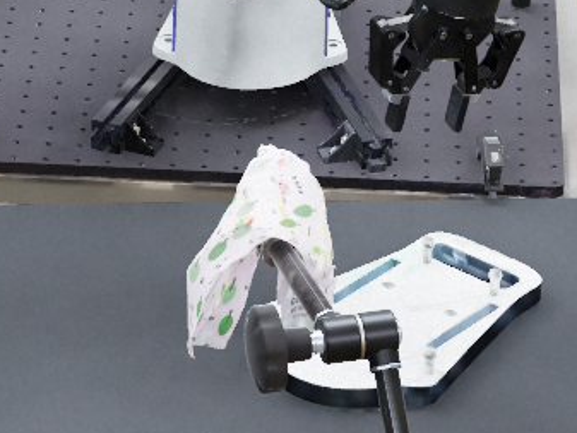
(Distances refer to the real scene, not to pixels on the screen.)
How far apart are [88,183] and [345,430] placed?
488mm

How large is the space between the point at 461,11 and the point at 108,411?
1.501 feet

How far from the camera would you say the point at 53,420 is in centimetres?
345.0

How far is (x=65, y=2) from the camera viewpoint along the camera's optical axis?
409.5cm

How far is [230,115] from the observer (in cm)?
390.5

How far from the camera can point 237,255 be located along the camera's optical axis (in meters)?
3.286

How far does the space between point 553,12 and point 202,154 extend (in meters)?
0.469

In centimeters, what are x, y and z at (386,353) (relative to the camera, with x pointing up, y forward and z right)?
(-10.7, 315.3, 7.6)

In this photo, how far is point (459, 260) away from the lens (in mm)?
3674

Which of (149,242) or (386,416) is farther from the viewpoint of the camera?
(149,242)

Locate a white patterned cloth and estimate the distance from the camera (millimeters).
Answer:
(231, 254), 3290 millimeters

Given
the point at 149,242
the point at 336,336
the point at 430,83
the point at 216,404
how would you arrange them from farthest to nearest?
the point at 430,83 → the point at 149,242 → the point at 216,404 → the point at 336,336

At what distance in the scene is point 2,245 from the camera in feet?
12.116

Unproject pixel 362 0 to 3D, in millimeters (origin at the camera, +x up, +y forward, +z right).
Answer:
(220, 4119, 75)

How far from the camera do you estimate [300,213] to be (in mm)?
3304

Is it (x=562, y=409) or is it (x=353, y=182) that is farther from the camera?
(x=353, y=182)

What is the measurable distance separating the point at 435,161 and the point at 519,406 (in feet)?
1.371

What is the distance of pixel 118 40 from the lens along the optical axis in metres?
4.029
